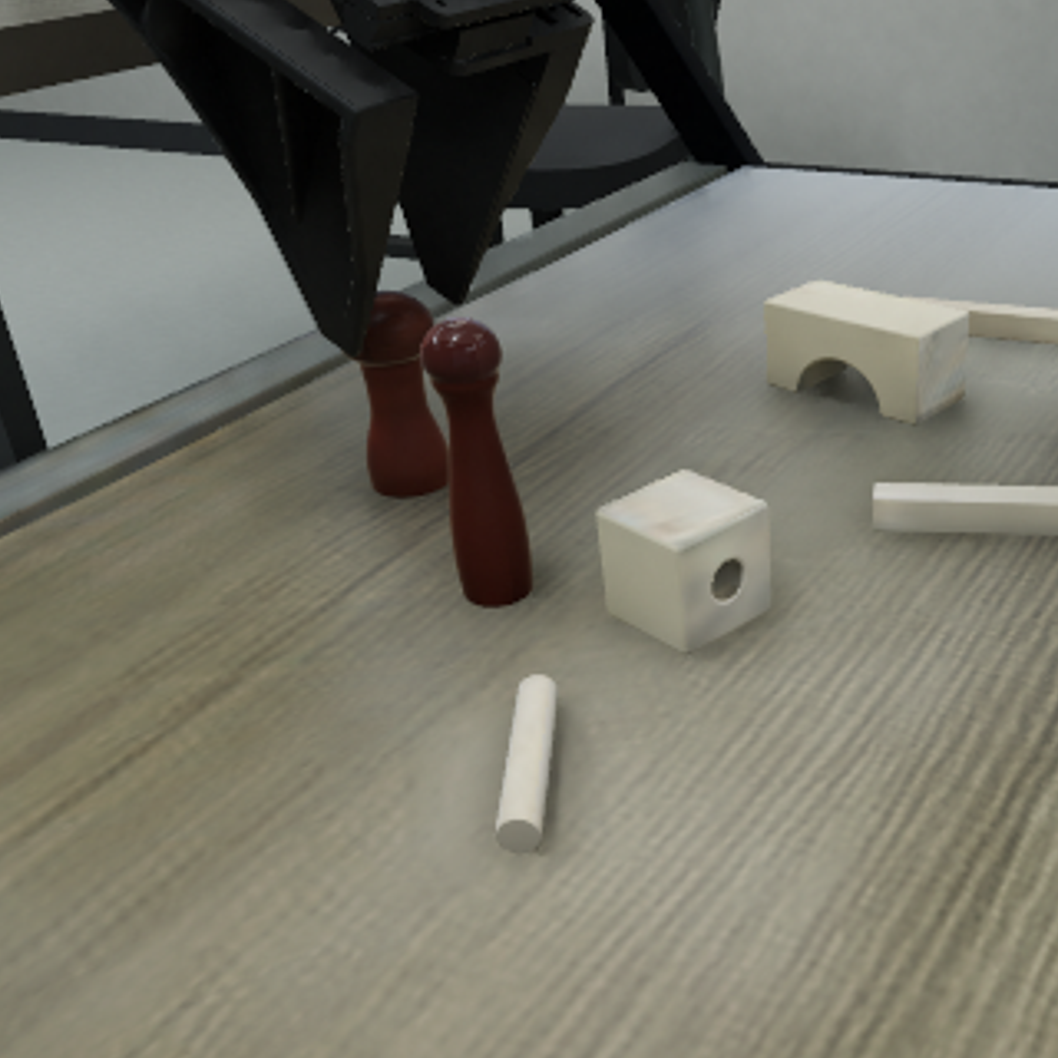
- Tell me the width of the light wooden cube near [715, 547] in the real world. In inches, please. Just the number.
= 1.6
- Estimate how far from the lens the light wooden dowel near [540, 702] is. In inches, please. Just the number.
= 10.9
